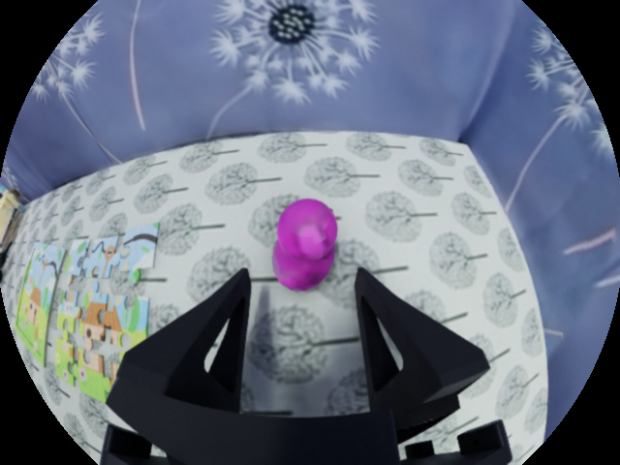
From the spot at pixel x=193, y=316 to the magenta toy at x=313, y=258 it is 73 mm.
Straight-line distance, the spot at pixel x=94, y=300 to the spot at pixel x=381, y=365: 226 mm.
The segment joining the spot at pixel x=189, y=313 and the spot at pixel x=224, y=376 has a length of 41 mm.
